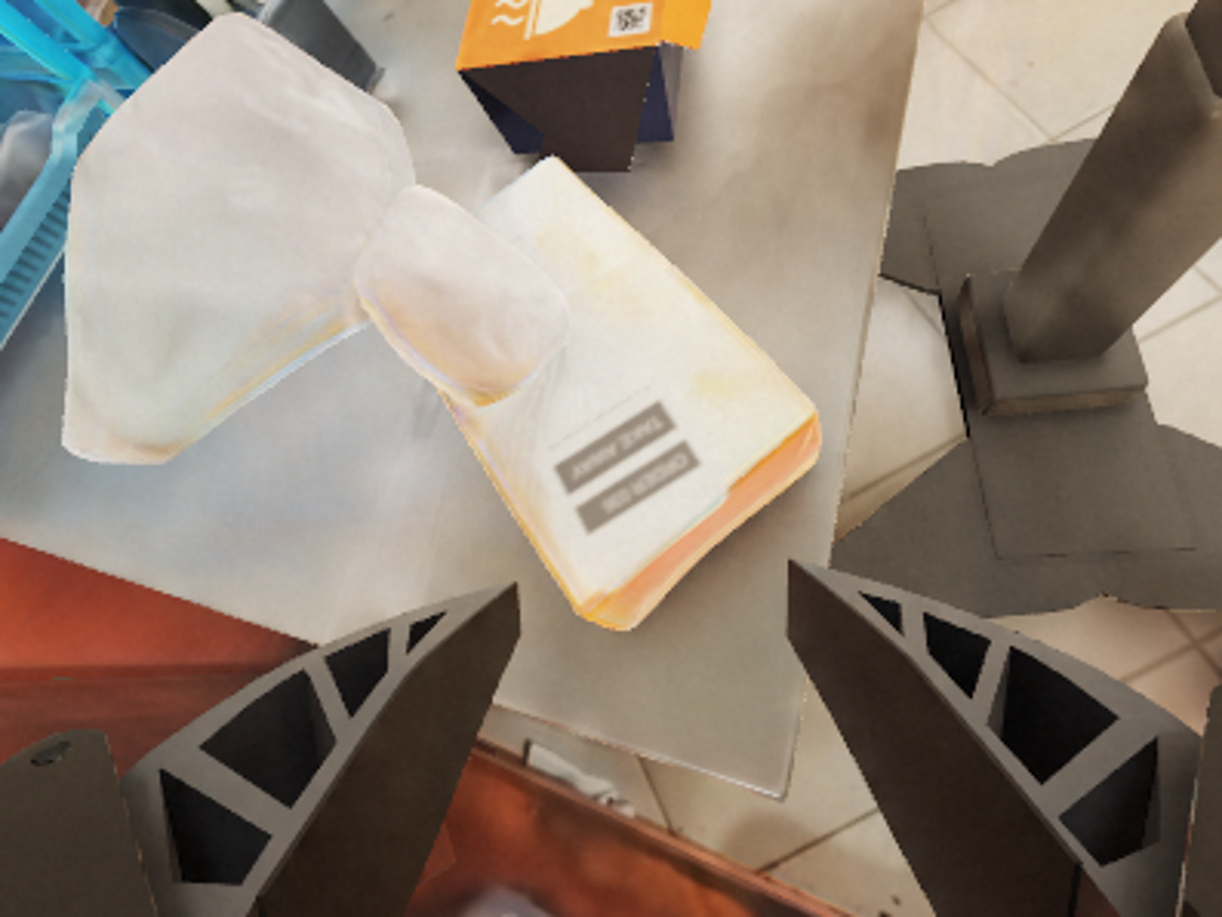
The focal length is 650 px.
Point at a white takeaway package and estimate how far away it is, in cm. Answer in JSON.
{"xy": [607, 447], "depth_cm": 25.2}
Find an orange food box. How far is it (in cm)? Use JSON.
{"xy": [607, 38], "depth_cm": 32.0}
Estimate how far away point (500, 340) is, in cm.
22.9
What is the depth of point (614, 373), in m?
0.259
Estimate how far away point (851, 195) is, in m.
0.338
